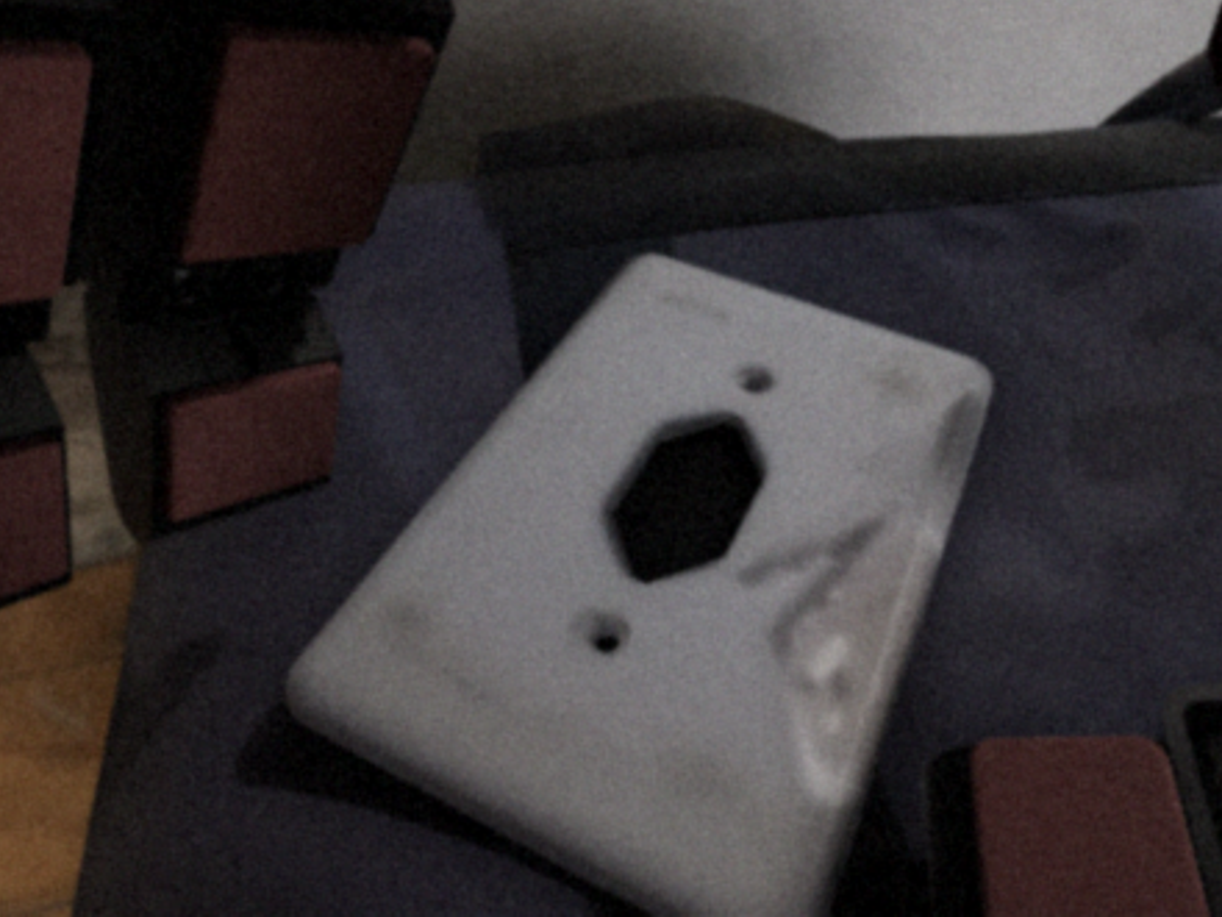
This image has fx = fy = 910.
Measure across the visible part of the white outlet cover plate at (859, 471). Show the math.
Real size ~ 8.0 cm
Edges: (425, 507), (905, 667)
Size in the image = sqrt((905 - 425)**2 + (667 - 507)**2) = 506 px
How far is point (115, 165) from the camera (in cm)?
10.1
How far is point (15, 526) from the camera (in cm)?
10.5
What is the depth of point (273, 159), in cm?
9.7
